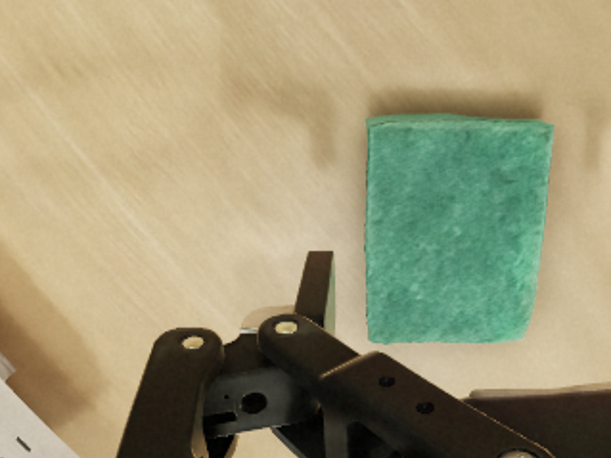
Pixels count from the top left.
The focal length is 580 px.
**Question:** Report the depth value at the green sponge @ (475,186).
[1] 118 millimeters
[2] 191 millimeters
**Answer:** 2

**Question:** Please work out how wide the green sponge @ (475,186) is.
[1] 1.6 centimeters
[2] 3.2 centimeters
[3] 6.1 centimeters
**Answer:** 3

